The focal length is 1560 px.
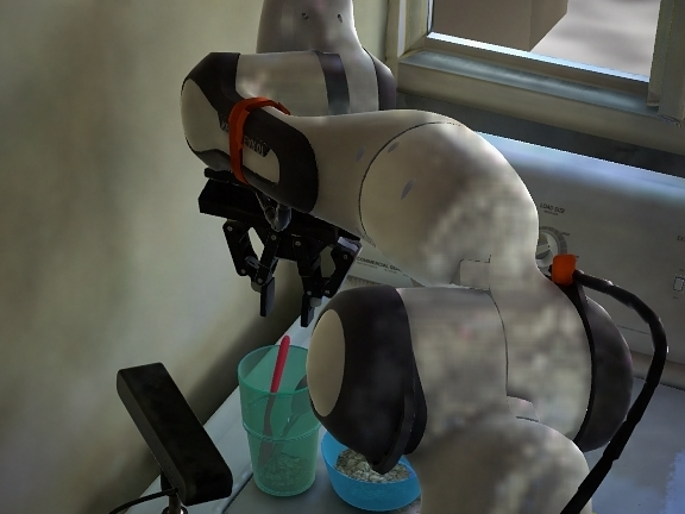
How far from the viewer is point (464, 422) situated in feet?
3.144

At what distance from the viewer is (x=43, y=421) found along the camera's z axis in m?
1.507

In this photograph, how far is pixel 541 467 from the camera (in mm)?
919

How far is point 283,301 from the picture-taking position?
78.92 inches

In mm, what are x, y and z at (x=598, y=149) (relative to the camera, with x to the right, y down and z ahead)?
(344, -144, 2097)

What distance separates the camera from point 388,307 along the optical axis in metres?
0.977

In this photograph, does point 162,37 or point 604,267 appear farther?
point 604,267

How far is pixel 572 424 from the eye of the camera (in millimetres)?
1011

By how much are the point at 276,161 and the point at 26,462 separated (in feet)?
1.603

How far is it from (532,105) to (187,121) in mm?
867

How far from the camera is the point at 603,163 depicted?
73.93 inches

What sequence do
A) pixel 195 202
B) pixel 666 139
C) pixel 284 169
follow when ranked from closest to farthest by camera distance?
pixel 284 169
pixel 195 202
pixel 666 139

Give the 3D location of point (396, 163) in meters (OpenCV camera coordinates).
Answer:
(0.037, -0.064, 1.069)

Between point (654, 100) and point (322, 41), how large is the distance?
0.823 metres

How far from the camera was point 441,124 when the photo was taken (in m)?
1.098

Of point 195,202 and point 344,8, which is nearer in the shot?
point 344,8

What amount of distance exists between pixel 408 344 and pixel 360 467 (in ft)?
2.242

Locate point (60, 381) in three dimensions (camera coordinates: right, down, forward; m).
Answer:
(-0.274, 0.121, 1.518)

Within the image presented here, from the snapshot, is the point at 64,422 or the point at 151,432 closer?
the point at 151,432

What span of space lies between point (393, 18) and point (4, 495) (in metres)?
0.918

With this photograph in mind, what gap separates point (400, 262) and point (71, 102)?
0.472 metres

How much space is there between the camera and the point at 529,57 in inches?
83.15

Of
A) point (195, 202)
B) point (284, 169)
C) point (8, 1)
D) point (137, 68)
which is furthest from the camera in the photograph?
point (195, 202)
